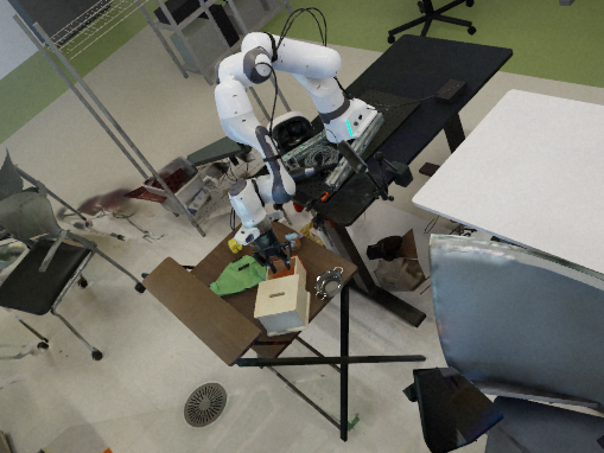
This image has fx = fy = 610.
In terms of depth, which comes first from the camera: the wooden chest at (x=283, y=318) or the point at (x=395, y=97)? The wooden chest at (x=283, y=318).
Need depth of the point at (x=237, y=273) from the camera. 2.32 m.
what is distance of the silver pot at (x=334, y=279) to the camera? 2.11 m.
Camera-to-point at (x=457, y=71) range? 2.50 m.
